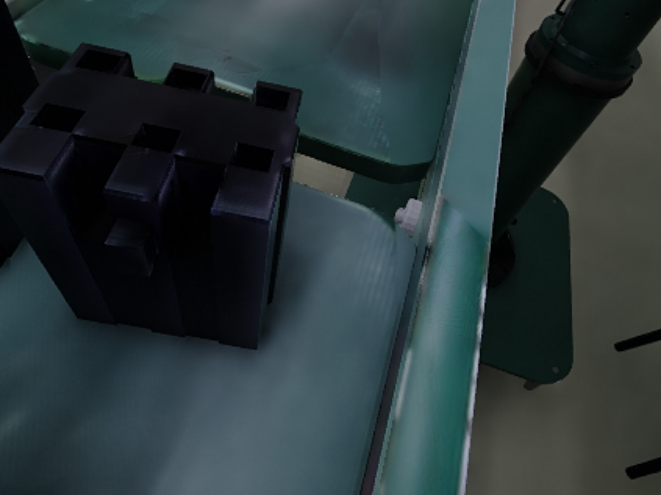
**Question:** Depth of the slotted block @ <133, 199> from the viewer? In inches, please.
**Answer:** 6.6 inches.

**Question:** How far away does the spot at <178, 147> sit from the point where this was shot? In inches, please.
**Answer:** Its depth is about 7.2 inches.

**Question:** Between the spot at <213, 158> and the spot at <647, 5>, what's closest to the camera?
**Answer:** the spot at <213, 158>

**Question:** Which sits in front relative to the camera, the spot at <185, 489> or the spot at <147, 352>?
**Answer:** The spot at <185, 489>, I think.

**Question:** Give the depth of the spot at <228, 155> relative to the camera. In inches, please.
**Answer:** Roughly 7.2 inches.

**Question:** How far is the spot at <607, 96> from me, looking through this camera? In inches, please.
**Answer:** Looks like 22.7 inches.

